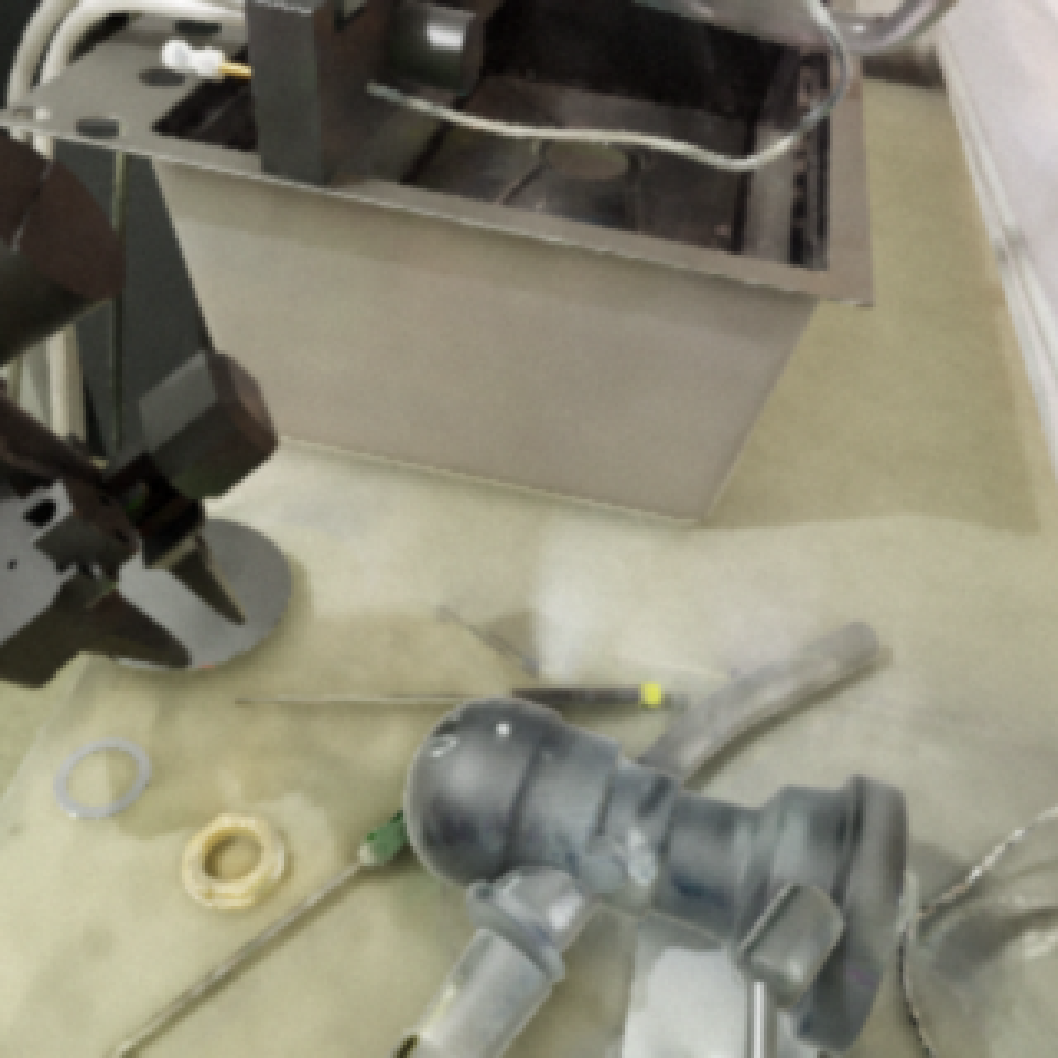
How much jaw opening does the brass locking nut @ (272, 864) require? About 2 in.
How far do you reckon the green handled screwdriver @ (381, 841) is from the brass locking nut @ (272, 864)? About 2 in.
